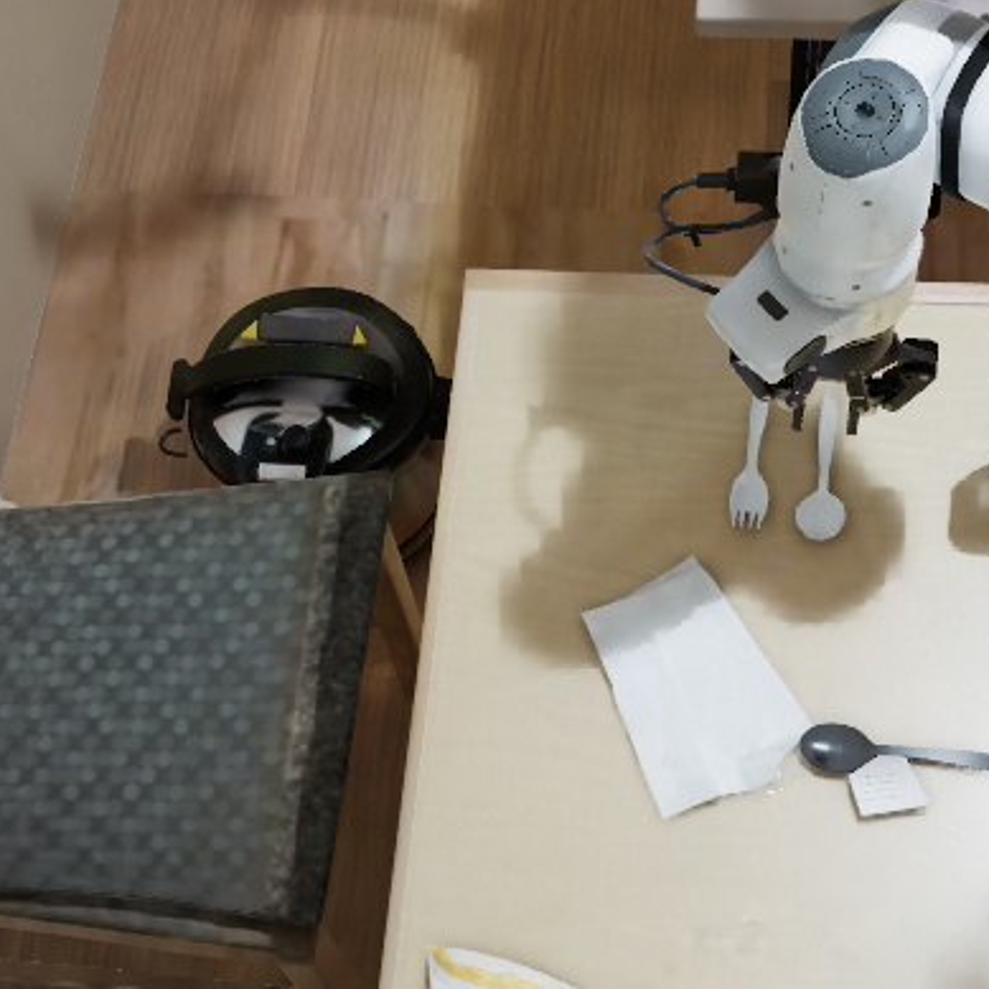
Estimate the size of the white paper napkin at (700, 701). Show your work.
Actual size ≈ 16.8 cm
Endpoints: (639, 587), (747, 788)
Apparent size = sqrt((747 - 639)^2 + (788 - 587)^2) = 228 px
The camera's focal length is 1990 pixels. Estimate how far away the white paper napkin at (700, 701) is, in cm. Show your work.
Depth = focal length * actual size / apparent size = 1990 * 16.8 / 228 = 146.6 cm
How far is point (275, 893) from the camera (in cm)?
167.5
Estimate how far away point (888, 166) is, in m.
1.09
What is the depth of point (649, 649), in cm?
143.3
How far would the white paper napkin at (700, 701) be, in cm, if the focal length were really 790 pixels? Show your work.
Depth = focal length * actual size / apparent size = 790 * 16.8 / 228 = 58.2 cm
